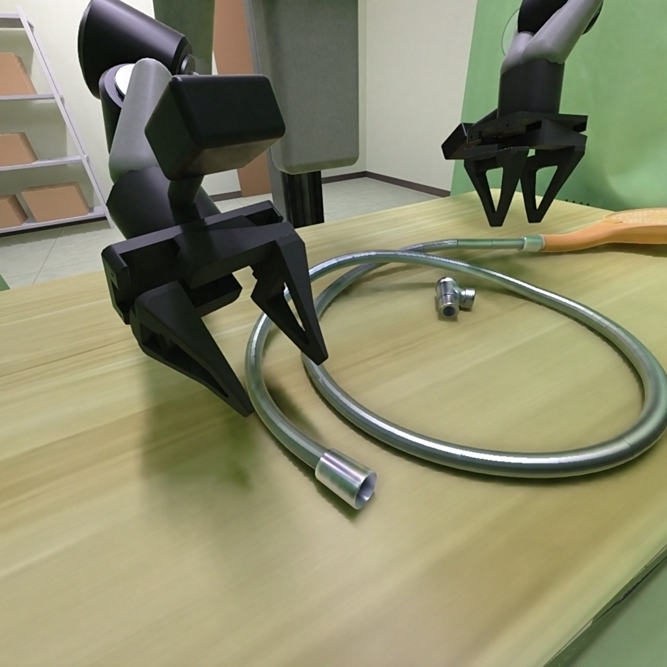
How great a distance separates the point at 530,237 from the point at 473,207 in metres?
0.26

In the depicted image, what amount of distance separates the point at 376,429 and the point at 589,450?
130 mm

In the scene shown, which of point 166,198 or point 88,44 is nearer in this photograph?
point 166,198

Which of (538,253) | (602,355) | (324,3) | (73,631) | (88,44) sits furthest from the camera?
(324,3)

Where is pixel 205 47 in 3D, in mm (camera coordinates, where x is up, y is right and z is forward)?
(382, -171, 447)

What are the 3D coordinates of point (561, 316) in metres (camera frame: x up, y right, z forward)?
(0.018, 0.241, 0.354)

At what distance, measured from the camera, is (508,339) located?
1.074 ft

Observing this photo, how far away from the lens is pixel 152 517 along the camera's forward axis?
203 mm

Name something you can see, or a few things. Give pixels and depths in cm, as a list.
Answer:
- silver angle valve fitting [450,303]: 34.8 cm
- silver metal shower hose [596,456]: 20.2 cm
- metal coupling nut [339,478]: 19.4 cm

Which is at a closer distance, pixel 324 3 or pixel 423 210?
pixel 324 3

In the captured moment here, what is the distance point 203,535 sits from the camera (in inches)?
7.59

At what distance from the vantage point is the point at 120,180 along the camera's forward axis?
0.604 feet

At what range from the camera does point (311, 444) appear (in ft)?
0.71

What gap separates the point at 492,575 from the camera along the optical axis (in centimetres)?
16.9

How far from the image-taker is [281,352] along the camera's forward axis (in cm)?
32.9

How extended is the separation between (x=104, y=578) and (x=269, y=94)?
24.7 centimetres

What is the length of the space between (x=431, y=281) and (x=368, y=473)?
30.6cm

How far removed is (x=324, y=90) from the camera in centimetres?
59.7
